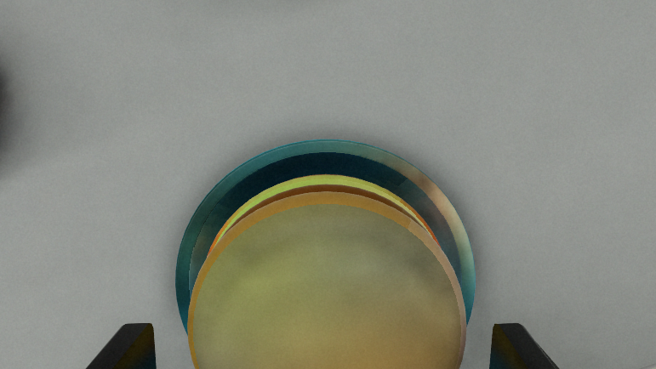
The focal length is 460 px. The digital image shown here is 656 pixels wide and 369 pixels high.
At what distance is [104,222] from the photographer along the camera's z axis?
170mm

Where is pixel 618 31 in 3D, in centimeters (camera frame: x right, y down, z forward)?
(10.8, -5.7, 16.9)

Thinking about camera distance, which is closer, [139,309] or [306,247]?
[306,247]

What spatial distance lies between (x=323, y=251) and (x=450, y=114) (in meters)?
0.092

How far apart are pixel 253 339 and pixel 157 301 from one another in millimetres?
83

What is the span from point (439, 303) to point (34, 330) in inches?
5.98

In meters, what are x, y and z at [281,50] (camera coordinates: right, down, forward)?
(-0.017, -0.050, 0.169)

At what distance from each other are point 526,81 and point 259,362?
5.33 inches

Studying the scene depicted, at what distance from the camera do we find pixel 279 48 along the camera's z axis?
0.169m

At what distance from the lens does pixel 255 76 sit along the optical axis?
0.169 metres

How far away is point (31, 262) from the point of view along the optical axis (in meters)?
0.170

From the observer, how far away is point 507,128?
0.557 ft

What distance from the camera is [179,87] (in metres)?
0.169

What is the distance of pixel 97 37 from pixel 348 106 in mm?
96

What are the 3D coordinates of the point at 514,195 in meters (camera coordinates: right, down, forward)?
(0.069, 0.004, 0.170)

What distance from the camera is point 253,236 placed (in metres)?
0.103

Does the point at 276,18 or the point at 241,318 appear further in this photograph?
the point at 276,18

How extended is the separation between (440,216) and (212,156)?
0.277ft

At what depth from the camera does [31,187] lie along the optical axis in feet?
0.557

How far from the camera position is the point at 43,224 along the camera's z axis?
170mm

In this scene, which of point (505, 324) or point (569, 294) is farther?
point (569, 294)
